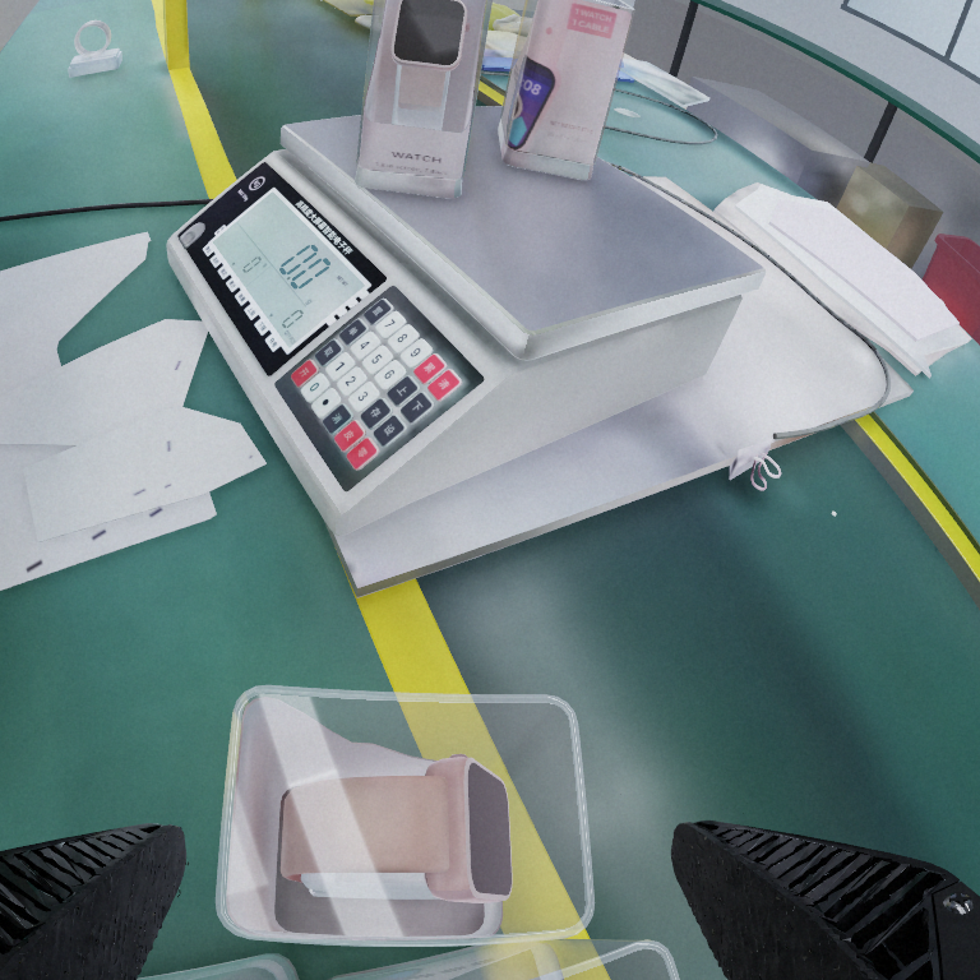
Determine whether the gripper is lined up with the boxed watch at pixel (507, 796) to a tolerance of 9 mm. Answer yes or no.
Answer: No.
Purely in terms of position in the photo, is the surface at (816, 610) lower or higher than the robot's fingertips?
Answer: Higher.
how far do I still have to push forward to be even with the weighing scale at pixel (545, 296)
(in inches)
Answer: 7.5 in.
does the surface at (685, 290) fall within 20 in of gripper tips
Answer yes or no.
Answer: Yes.
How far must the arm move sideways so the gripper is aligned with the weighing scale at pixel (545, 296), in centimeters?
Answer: Right 6.0 cm.
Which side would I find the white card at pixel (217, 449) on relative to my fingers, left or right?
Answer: Left.
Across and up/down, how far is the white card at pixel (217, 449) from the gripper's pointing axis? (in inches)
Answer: Left 4.6 in / up 3.3 in.
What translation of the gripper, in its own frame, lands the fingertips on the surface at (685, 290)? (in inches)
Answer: Right 5.9 in / up 6.9 in / forward 8.6 in.
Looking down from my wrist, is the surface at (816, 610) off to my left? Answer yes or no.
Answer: No.
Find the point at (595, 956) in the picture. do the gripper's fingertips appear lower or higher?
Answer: Higher.
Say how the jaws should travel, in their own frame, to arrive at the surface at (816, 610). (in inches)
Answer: Right 9.9 in / down 0.7 in / forward 9.3 in.
